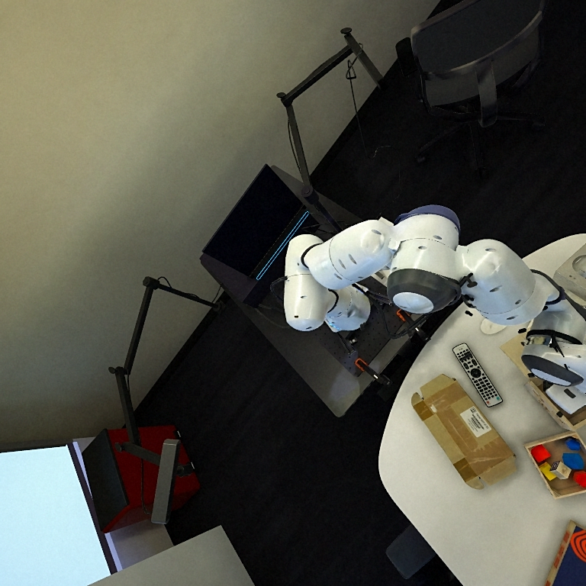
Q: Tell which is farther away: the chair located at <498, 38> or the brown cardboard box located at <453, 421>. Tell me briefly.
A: The chair, I'd say.
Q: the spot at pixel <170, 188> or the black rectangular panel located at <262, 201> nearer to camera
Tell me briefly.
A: The black rectangular panel located at <262, 201> is closer.
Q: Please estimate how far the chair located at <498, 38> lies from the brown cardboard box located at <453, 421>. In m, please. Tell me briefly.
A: Roughly 1.48 m in a straight line.
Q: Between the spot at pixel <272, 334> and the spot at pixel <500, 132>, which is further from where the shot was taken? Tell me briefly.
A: The spot at pixel <500, 132> is deeper.
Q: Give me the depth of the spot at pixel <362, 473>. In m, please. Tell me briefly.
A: I'd say 1.87 m.
